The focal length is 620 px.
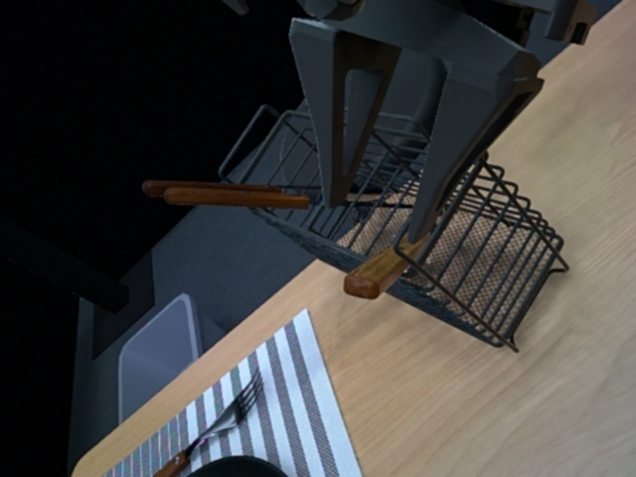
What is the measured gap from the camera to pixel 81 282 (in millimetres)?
2084

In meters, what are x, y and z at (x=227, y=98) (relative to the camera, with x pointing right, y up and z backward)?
(-0.293, 0.449, -2.005)

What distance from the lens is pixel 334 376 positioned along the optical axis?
485mm

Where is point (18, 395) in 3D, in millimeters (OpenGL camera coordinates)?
(-805, -420, -1674)

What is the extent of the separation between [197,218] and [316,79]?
6.585 feet

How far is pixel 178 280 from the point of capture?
205.0 centimetres

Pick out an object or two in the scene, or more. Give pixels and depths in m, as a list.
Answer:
- brown handled utensil [246, 201]: 0.427 m
- black wire utensil basket [435, 311]: 0.378 m
- fork [228, 413]: 0.534 m

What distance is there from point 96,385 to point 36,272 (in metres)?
0.41

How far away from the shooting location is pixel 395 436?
0.42m

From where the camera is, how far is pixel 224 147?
2.10m

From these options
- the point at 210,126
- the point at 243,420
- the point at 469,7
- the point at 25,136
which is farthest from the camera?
the point at 210,126

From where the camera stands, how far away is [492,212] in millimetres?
411

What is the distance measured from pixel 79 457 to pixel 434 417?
1.76 metres

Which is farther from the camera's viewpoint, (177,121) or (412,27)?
(177,121)

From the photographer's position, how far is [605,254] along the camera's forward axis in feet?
1.28

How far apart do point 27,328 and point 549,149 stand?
1.76 m

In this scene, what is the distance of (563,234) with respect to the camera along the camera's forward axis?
418mm

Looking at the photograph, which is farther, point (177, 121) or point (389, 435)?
point (177, 121)
